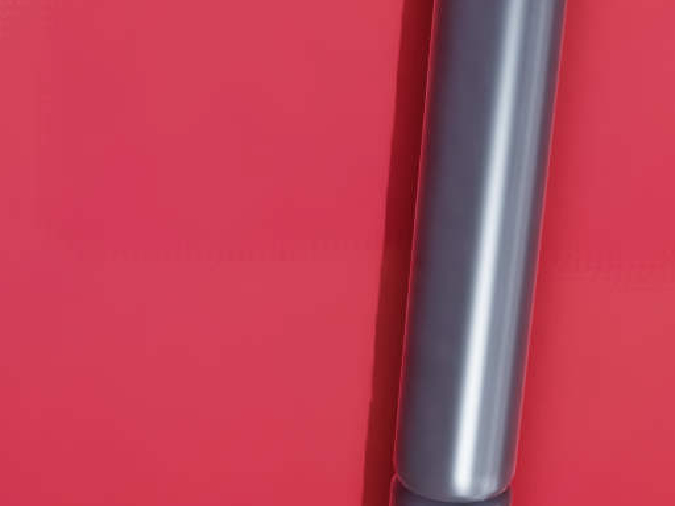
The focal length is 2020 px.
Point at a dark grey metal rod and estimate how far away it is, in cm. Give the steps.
Position in the image: (458, 251)
Edges: (419, 168), (546, 182)
Size in the image = √((546 - 419)² + (182 - 168)²) = 128 px
Real size ≈ 1.1 cm
Distance from the camera = focal length · real size / size in the image = 2020 · 1.1 / 128 = 17.4 cm
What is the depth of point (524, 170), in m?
0.17
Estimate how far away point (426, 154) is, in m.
0.17
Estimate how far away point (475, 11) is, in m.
0.17
